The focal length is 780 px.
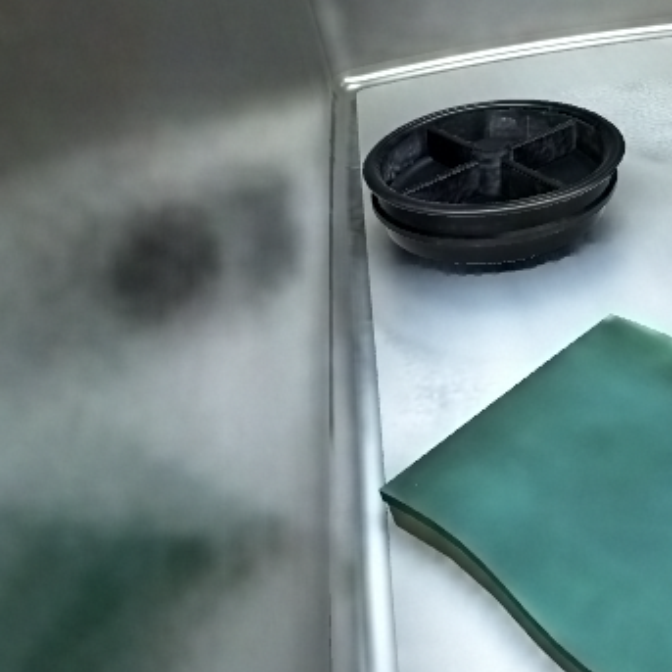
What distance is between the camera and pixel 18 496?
6.3cm

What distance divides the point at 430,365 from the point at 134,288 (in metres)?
0.11

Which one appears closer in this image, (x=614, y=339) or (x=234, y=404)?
(x=234, y=404)

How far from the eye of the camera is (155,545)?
86 millimetres

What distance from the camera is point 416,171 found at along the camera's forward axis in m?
0.27

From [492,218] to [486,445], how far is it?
0.08 m

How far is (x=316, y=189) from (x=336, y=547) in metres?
0.13

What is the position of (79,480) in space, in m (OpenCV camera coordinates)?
(-0.026, 0.014, 0.074)

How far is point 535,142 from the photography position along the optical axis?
0.24 m

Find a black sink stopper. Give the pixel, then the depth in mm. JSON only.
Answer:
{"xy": [508, 157], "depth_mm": 235}

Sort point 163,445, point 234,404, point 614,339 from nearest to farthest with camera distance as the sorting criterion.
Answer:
point 163,445 < point 234,404 < point 614,339

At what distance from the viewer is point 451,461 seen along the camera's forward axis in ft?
0.50

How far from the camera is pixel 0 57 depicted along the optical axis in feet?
0.24

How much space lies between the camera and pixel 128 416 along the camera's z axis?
0.292 ft

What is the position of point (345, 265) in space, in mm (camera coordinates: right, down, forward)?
(3, -22, 240)

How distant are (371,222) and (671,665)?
7.22 inches

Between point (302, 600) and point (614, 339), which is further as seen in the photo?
point (614, 339)

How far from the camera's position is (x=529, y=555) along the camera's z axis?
130 mm
